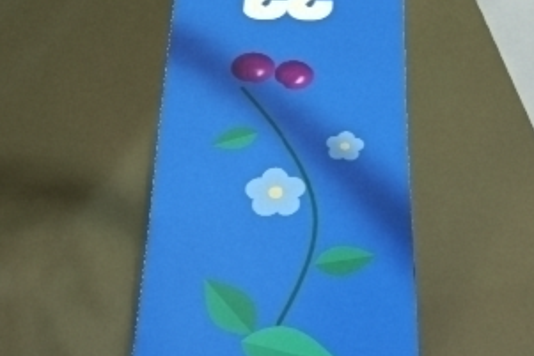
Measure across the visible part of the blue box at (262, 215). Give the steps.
True size ≈ 5.6 cm
Endpoints: (149, 215), (411, 215)
Apparent size = 411 − 149 = 262 px
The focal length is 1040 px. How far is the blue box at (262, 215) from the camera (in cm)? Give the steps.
Depth = focal length × true size / apparent size = 1040 × 5.6 / 262 = 22.2 cm
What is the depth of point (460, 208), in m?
0.410
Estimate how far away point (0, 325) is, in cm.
38.9
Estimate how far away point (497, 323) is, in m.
0.382
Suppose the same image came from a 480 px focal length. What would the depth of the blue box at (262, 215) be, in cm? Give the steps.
Depth = focal length × true size / apparent size = 480 × 5.6 / 262 = 10.3 cm
